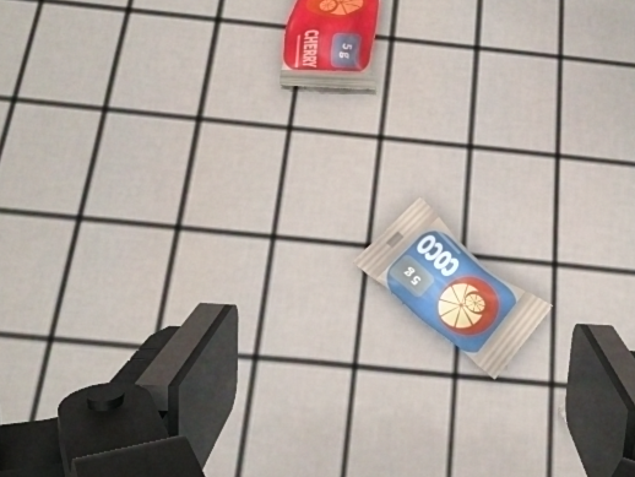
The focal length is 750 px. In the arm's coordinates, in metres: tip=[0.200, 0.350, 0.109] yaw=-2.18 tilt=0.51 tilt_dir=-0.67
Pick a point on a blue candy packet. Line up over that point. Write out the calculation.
Blue candy packet: at (403, 258)
Where the gripper would land: (385, 385)
Error right in the picture ~ 0.004 m
Error up in the picture ~ 0.048 m
Picture right, in the arm's axes = (cos(yaw), sin(yaw)) = (cos(-2.18), sin(-2.18)) = (-0.572, -0.820)
Picture up, in the arm's axes = (-sin(yaw), cos(yaw)) = (0.820, -0.572)
Move = error right * picture right + error up * picture up = 0.004 * (-0.572, -0.820) + 0.048 * (0.820, -0.572) = (0.037, -0.031) m
Goal = tip + move = (0.200, 0.350) + (0.037, -0.031) = (0.237, 0.319) m
Distance to move = sqrt(0.037**2 + (-0.031)**2) = 0.048 m
Lined up before the move (within 0.02 m)? 0.048 >= 0.02, so no
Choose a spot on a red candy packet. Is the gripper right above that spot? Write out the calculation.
Red candy packet: at (341, 22)
Where the gripper would land: (385, 385)
Error right in the picture ~ -0.030 m
Error up in the picture ~ 0.149 m
Picture right, in the arm's axes = (cos(yaw), sin(yaw)) = (cos(-2.18), sin(-2.18)) = (-0.572, -0.820)
Picture up, in the arm's axes = (-sin(yaw), cos(yaw)) = (0.820, -0.572)
Move = error right * picture right + error up * picture up = -0.030 * (-0.572, -0.820) + 0.149 * (0.820, -0.572) = (0.139, -0.061) m
Goal = tip + move = (0.200, 0.350) + (0.139, -0.061) = (0.339, 0.289) m
Distance to move = sqrt(0.139**2 + (-0.061)**2) = 0.152 m
Lined up (within 0.02 m)? 0.152 >= 0.02, so no
